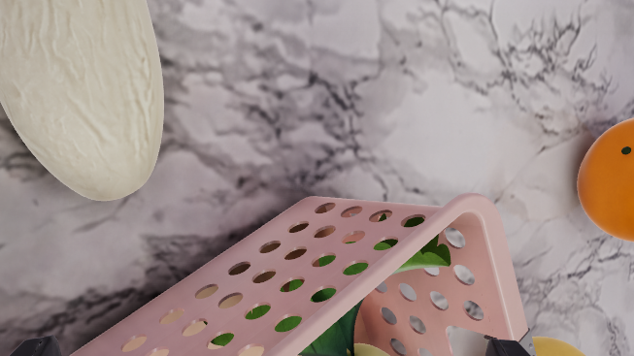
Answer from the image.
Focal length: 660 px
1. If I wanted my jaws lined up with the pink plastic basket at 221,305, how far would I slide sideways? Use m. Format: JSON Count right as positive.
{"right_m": -0.024}
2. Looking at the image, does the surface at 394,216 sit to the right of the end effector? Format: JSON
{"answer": true}
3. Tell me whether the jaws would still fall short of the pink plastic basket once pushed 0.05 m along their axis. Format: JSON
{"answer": true}
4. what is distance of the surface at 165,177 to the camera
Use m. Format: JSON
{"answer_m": 0.245}
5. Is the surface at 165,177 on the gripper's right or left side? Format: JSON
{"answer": "left"}
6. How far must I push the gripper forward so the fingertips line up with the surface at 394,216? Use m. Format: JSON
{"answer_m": 0.112}
